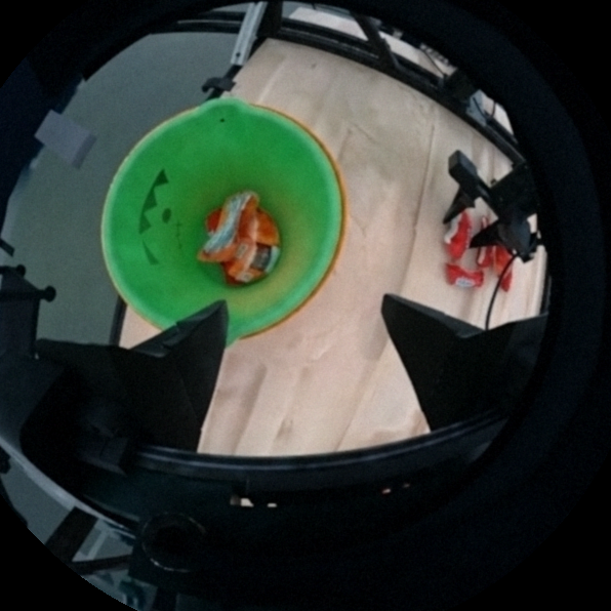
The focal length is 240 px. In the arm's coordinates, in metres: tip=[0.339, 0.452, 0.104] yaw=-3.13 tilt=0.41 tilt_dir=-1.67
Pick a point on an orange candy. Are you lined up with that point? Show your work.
Orange candy: at (229, 245)
Going straight down, the gripper lands at: (298, 301)
Offset right in the image ≈ -0.053 m
Offset up in the image ≈ 0.050 m
Image right, in the arm's axes = (cos(yaw), sin(yaw)) = (cos(-3.13), sin(-3.13)) = (-1.000, -0.012)
Image up, in the arm's axes = (-sin(yaw), cos(yaw)) = (0.012, -1.000)
Move = offset right × image right + offset up × image up = -0.053 × (-1.000, -0.012) + 0.050 × (0.012, -1.000) = (0.054, -0.049) m
Target = tip + move = (0.339, 0.452) + (0.054, -0.049) = (0.393, 0.403) m
Distance to move = √(0.054² + (-0.049)²) = 0.073 m
Lined up (within 0.02 m)? 0.073 ≥ 0.02, so no
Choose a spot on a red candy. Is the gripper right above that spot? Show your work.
Red candy: at (462, 278)
Going straight down, the gripper lands at: (298, 301)
Offset right in the image ≈ 0.252 m
Offset up in the image ≈ 0.012 m
Image right, in the arm's axes = (cos(yaw), sin(yaw)) = (cos(-3.13), sin(-3.13)) = (-1.000, -0.012)
Image up, in the arm's axes = (-sin(yaw), cos(yaw)) = (0.012, -1.000)
Move = offset right × image right + offset up × image up = 0.252 × (-1.000, -0.012) + 0.012 × (0.012, -1.000) = (-0.252, -0.015) m
Target = tip + move = (0.339, 0.452) + (-0.252, -0.015) = (0.087, 0.437) m
Distance to move = √((-0.252)² + (-0.015)²) = 0.252 m
Lined up (within 0.02 m)? 0.252 ≥ 0.02, so no
